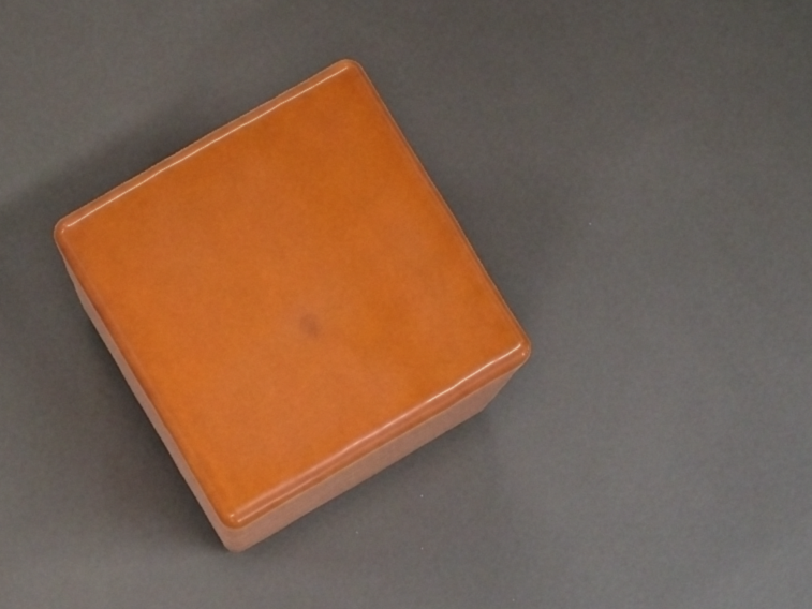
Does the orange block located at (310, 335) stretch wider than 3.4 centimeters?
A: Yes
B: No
A: Yes
